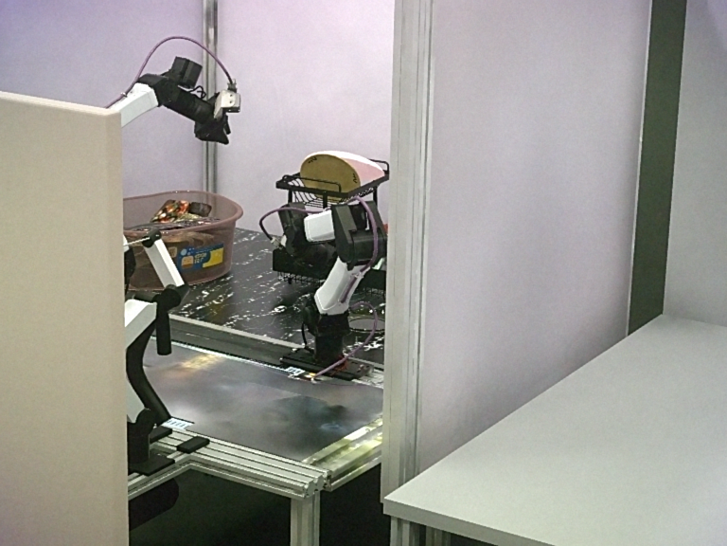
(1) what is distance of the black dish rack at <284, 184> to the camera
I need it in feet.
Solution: 14.0
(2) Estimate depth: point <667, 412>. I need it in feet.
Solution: 11.9
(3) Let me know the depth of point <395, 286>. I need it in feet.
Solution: 10.7
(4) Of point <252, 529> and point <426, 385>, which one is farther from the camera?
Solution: point <252, 529>
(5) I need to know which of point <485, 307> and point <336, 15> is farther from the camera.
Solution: point <336, 15>
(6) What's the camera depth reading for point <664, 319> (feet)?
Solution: 13.8
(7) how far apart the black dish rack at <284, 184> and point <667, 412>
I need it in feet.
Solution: 3.8
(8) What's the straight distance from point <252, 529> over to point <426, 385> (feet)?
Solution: 4.8
